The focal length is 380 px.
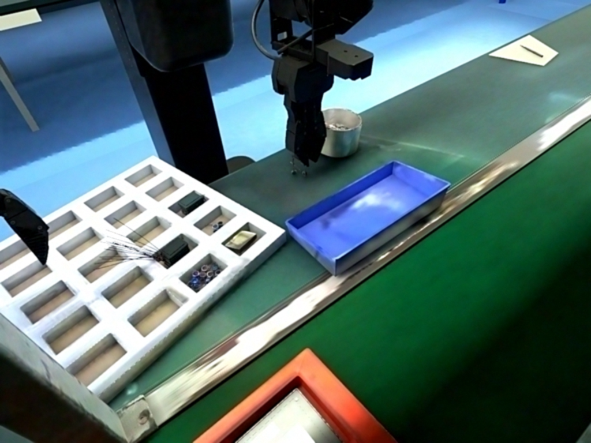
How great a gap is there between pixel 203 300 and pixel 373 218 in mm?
297

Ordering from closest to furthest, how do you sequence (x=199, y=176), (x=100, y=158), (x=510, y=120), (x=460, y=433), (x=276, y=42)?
(x=460, y=433), (x=276, y=42), (x=510, y=120), (x=199, y=176), (x=100, y=158)

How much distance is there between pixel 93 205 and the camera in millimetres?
677

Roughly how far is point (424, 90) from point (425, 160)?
29.6cm

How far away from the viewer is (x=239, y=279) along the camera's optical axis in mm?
538

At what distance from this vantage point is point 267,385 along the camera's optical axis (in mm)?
420

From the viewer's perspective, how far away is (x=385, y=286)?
0.54 meters

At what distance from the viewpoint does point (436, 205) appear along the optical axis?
2.037 ft

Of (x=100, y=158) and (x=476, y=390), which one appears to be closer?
(x=476, y=390)

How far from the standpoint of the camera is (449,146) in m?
0.75

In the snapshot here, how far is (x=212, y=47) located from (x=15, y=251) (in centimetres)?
49.4

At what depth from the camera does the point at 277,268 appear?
0.56m

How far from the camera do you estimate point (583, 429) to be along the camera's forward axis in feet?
1.29

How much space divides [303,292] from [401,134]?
44.2 cm

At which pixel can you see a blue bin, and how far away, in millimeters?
[339, 226], 610 millimeters

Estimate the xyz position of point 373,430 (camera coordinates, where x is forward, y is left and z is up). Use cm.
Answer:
(38.1, -7.8, -21.0)

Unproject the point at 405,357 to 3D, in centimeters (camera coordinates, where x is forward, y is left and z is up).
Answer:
(46.1, -13.4, -16.6)

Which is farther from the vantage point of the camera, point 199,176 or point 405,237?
point 199,176
